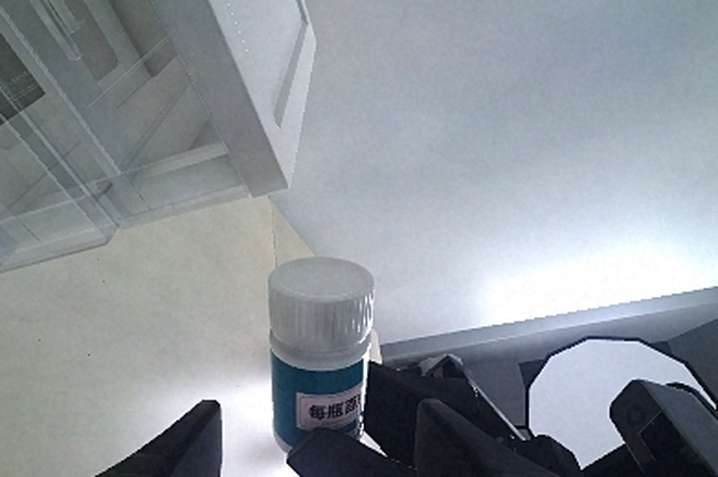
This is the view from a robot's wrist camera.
Operator: Relative to my gripper, is point [79, 395] on the left or the right?
Robot: left
Operator: how far should the hand go to the side and up or down to be in front of point [329, 377]
Measure in millimeters.
Robot: 3 to the right / 7 up
Operator: Robot, is point [193, 288] under 200 mm from your finger tips?
Robot: no
Operator: Depth to point [79, 395], please. Measure in millimeters. Number only.
Robot: 335
